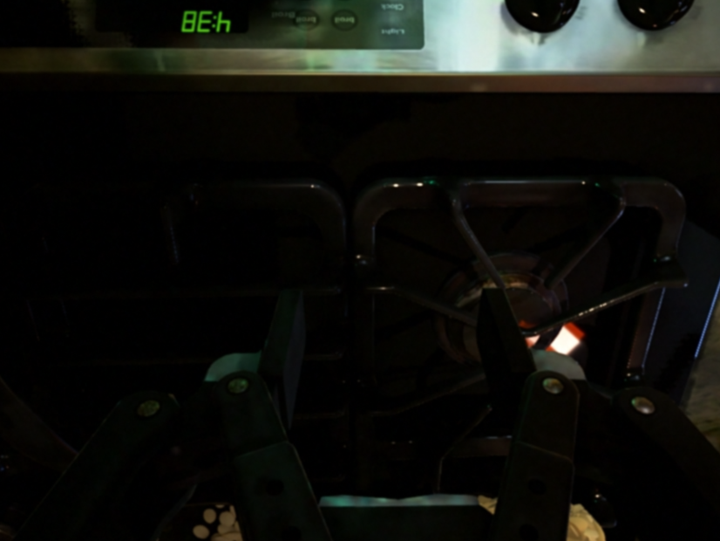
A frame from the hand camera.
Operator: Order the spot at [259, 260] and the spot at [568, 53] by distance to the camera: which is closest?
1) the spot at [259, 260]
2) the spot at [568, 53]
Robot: 2)
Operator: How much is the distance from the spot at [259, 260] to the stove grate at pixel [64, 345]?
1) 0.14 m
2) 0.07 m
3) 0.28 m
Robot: 1)
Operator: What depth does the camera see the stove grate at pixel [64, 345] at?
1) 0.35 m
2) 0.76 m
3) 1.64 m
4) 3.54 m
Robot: 1)
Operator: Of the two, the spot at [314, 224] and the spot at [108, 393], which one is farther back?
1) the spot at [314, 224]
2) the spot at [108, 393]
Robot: 2)
